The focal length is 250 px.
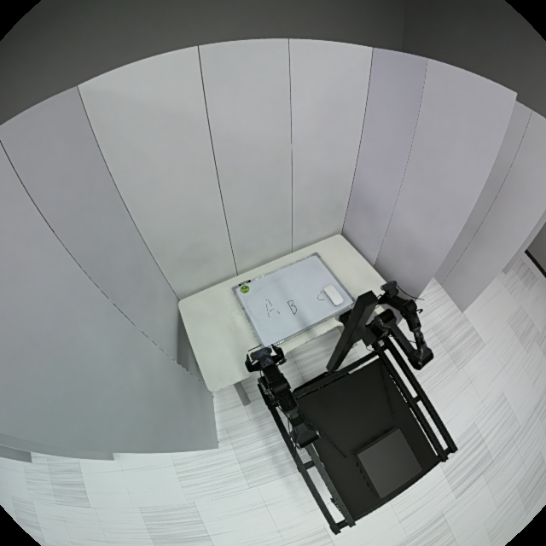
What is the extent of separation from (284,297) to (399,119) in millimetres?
1094

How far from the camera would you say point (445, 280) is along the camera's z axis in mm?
2161

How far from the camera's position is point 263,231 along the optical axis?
53.83 inches

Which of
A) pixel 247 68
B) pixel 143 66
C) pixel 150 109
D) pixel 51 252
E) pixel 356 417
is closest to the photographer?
pixel 51 252

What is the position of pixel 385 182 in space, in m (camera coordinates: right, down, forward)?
(0.572, -0.463, 1.111)

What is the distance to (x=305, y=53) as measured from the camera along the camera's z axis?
71.1 centimetres

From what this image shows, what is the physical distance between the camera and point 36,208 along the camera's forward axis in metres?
0.368

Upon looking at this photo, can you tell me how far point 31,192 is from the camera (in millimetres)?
346

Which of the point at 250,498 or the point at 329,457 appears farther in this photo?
the point at 250,498

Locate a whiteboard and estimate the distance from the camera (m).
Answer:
(264, 304), 1.360 m

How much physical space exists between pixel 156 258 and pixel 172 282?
20.9 centimetres

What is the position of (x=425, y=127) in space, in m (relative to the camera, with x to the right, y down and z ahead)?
(0.608, -0.581, 0.734)

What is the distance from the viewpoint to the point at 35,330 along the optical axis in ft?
1.106

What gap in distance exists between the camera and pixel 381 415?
0.957 meters

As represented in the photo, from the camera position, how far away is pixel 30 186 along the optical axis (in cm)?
34.1

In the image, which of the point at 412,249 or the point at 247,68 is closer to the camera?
the point at 247,68

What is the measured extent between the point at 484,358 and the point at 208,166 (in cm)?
276.5

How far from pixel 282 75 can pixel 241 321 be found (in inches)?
47.38
